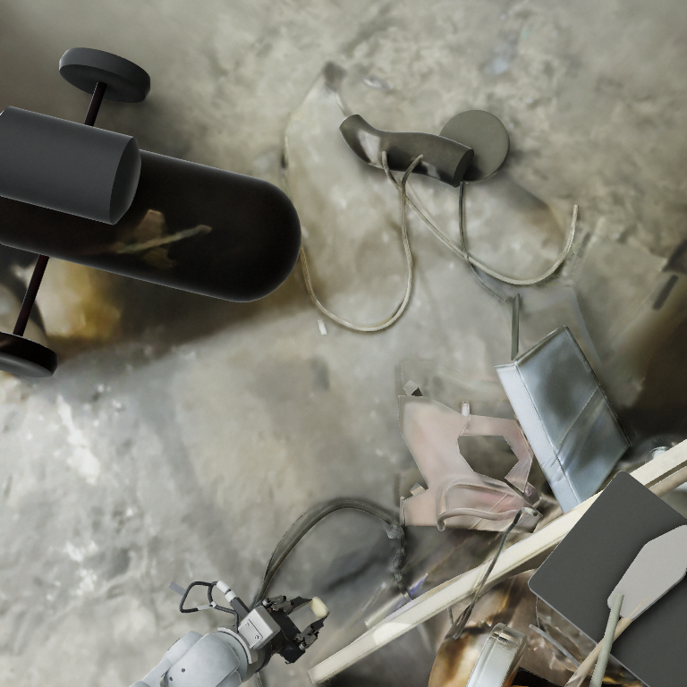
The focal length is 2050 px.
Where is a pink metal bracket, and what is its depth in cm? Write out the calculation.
Location: (453, 498)
Opposite edges: (413, 456), (534, 456)
Span in the image = 534 − 413 = 121 px
True span ≈ 17.2 cm
Depth = focal length × true span ÷ span in the image = 2050 × 17.2 ÷ 121 = 291.4 cm
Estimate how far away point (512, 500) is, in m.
2.888
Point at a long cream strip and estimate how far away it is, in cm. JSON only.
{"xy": [459, 586], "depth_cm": 273.1}
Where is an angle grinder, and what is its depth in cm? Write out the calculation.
Location: (470, 152)
Opposite edges: (354, 153), (509, 147)
Span in the image = √((509 − 354)² + (153 − 147)²) = 155 px
True span ≈ 23.5 cm
Depth = focal length × true span ÷ span in the image = 2050 × 23.5 ÷ 155 = 310.8 cm
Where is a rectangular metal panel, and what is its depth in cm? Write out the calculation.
Location: (570, 397)
Opposite edges: (531, 346), (600, 485)
Span in the image = √((600 − 531)² + (485 − 346)²) = 155 px
True span ≈ 23.0 cm
Depth = focal length × true span ÷ span in the image = 2050 × 23.0 ÷ 155 = 304.2 cm
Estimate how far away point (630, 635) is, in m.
2.184
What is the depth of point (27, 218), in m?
2.900
